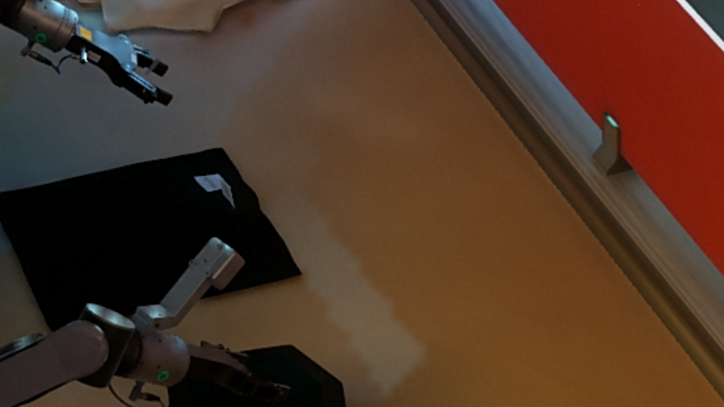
Estimate depth: the surface at (154, 1).
A: 24.1 ft
B: 53.8 ft
C: 16.1 ft
D: 36.0 ft
C
Please determine whether the surface at (80, 334) is closer to the camera than the surface at (12, 21).
A: Yes
B: No
A
Estimate how far the surface at (286, 393) lies from the surface at (80, 334) in the physical scene.
A: 2.8 ft
B: 1.7 ft
C: 1.1 ft
C
Compute the depth of the surface at (38, 290) in camera coordinates.
A: 26.0 ft
B: 8.0 ft
C: 4.5 ft
D: 14.5 ft
D
I'd like to know the distance between the surface at (234, 263) and the surface at (154, 1).
A: 3.6 ft
B: 5.5 ft
A
Along the viewing direction, how far away is the surface at (286, 393)?
A: 33.9 ft
B: 13.1 ft
C: 21.1 ft
D: 54.5 ft
B
is the surface at (194, 361) further away than 20 ft from cam
A: No
B: Yes
A
Depth of the surface at (234, 263) from the viewer?
A: 12.8 ft
B: 28.6 ft
C: 42.8 ft
D: 19.1 ft
A
